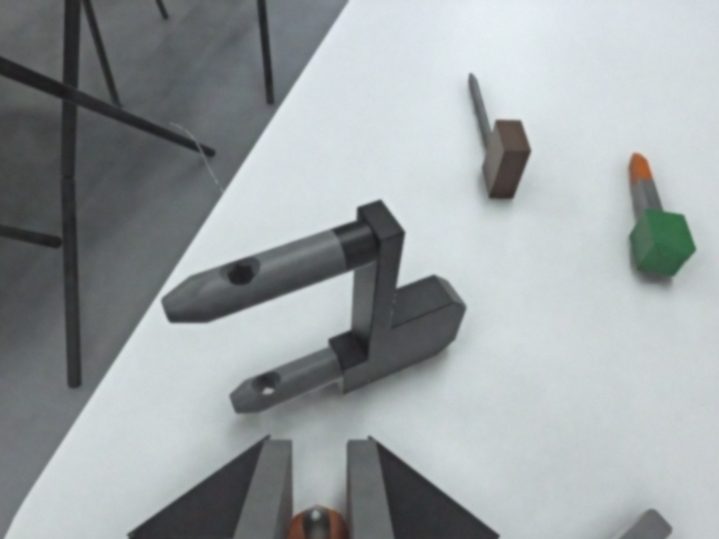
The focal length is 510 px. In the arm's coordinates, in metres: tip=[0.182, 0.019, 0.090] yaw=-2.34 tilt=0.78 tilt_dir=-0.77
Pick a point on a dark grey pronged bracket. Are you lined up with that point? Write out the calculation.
Dark grey pronged bracket: at (380, 346)
Going straight down, the gripper lands at: (321, 512)
Gap right in the picture ≈ 0.015 m
Gap up in the picture ≈ 0.034 m
Picture right, in the arm's axes = (cos(yaw), sin(yaw)) = (cos(-2.34), sin(-2.34)) = (-0.696, -0.718)
Picture up, in the arm's axes = (-sin(yaw), cos(yaw)) = (0.718, -0.696)
Move = gap right × picture right + gap up × picture up = 0.015 × (-0.696, -0.718) + 0.034 × (0.718, -0.696) = (0.014, -0.034) m
Target = tip + move = (0.182, 0.019) + (0.014, -0.034) = (0.196, -0.015) m
Distance to move = √(0.014² + (-0.034)²) = 0.037 m
Lined up (within 0.02 m)? 0.037 ≥ 0.02, so no
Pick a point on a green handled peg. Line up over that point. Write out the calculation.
Green handled peg: at (655, 229)
Going straight down, the gripper lands at: (321, 512)
Gap right in the picture ≈ 0.102 m
Gap up in the picture ≈ 0.080 m
Picture right, in the arm's axes = (cos(yaw), sin(yaw)) = (cos(-2.34), sin(-2.34)) = (-0.696, -0.718)
Picture up, in the arm's axes = (-sin(yaw), cos(yaw)) = (0.718, -0.696)
Move = gap right × picture right + gap up × picture up = 0.102 × (-0.696, -0.718) + 0.080 × (0.718, -0.696) = (-0.014, -0.129) m
Target = tip + move = (0.182, 0.019) + (-0.014, -0.129) = (0.168, -0.110) m
Distance to move = √((-0.014)² + (-0.129)²) = 0.130 m
Lined up to begin with (within 0.02 m)? 0.130 ≥ 0.02, so no
